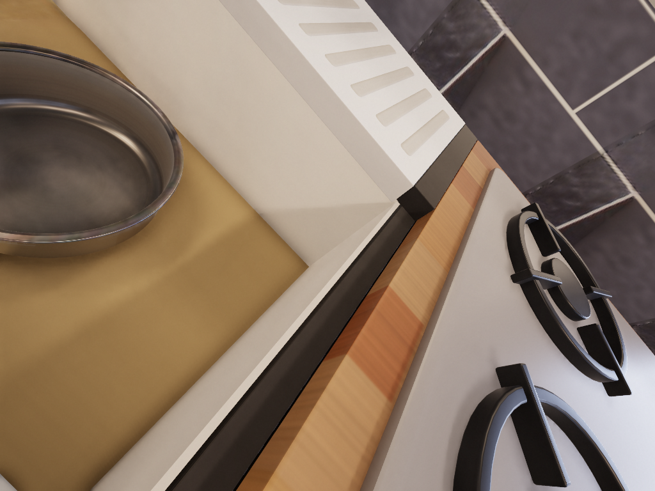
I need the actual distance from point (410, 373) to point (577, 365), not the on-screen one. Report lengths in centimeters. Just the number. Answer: 10.2
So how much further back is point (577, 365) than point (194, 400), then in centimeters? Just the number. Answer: 3.6
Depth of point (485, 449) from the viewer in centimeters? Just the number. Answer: 7.7
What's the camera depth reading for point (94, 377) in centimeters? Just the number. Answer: 12.2
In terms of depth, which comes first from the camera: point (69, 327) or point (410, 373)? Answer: point (410, 373)
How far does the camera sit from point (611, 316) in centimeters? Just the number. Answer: 18.2
